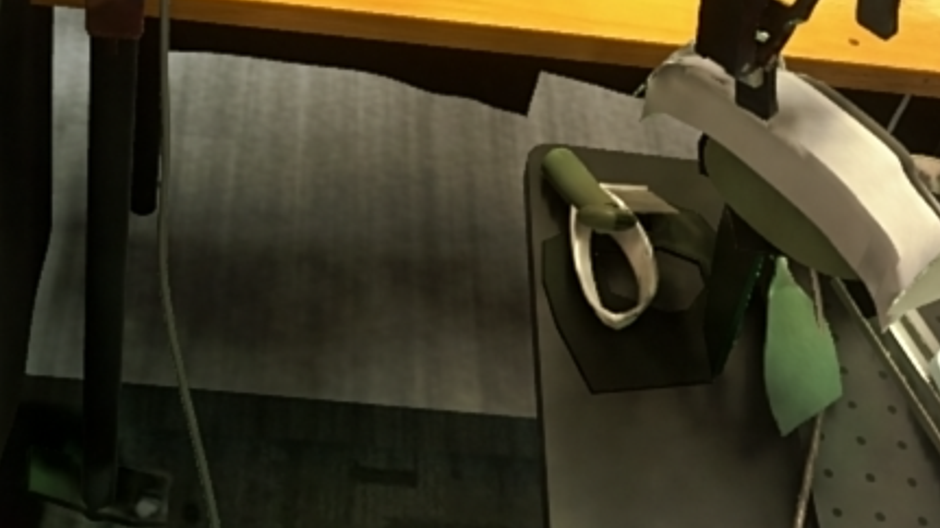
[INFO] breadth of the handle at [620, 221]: 1.8 in
